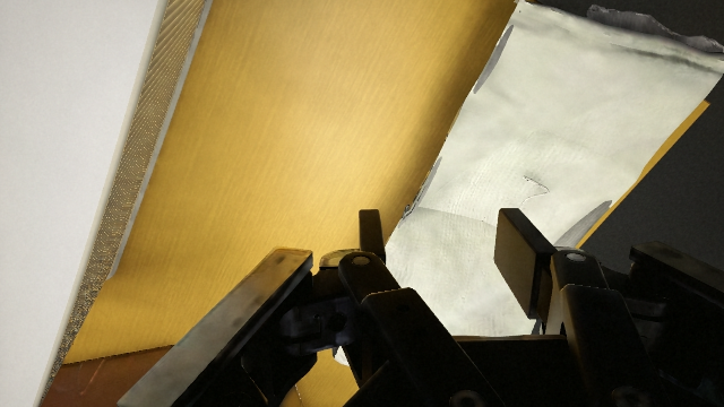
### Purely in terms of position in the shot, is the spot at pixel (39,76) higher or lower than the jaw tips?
higher

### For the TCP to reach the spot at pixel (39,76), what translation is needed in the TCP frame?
left by 164 millimeters; up by 50 millimeters; forward by 55 millimeters

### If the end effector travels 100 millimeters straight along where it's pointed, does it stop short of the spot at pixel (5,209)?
no

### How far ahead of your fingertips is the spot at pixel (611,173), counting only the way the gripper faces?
217 millimeters

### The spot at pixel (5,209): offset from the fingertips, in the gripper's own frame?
left by 205 millimeters; down by 17 millimeters; forward by 67 millimeters

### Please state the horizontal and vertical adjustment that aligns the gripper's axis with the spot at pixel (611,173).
right by 184 millimeters; down by 47 millimeters

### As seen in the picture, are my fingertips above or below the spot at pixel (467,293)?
above

